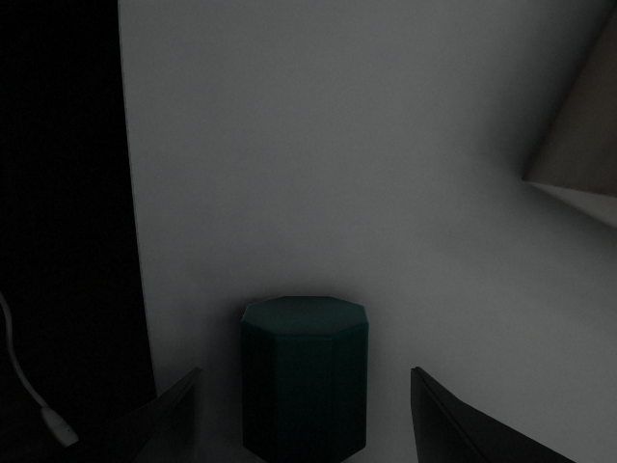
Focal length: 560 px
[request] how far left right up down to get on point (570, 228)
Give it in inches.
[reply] Right: 3.4 inches and up: 1.8 inches.
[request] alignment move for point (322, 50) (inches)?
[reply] Right: 0.2 inches and up: 4.0 inches.
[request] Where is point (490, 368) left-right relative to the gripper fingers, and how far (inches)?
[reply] Right: 2.5 inches.
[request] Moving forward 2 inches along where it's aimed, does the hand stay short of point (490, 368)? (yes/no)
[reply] No.
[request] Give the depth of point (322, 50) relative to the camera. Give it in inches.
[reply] 7.0 inches.
